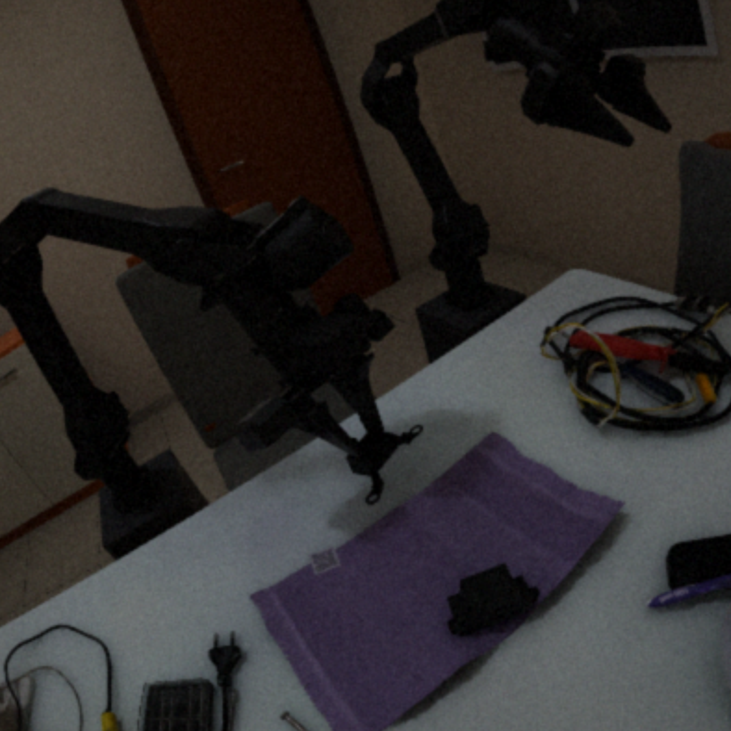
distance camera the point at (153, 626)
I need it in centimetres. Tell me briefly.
About 41.1 cm.

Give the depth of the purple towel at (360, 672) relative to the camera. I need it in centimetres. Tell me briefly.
About 32.9 cm.

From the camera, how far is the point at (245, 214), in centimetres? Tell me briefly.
The depth is 106.8 cm.

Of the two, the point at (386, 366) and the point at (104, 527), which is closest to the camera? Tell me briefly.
That's the point at (104, 527).

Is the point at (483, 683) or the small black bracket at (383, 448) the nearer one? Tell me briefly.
Looks like the point at (483, 683).

